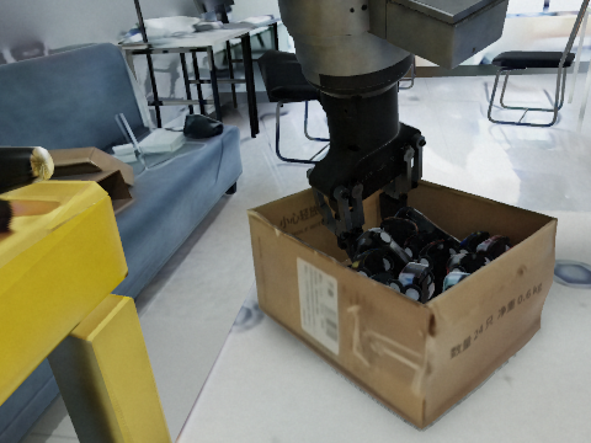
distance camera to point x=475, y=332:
27.4 centimeters
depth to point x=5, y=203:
22.0 centimeters
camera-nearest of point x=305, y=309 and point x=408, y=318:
point x=408, y=318
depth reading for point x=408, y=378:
27.0 centimeters
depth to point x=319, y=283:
30.7 centimeters
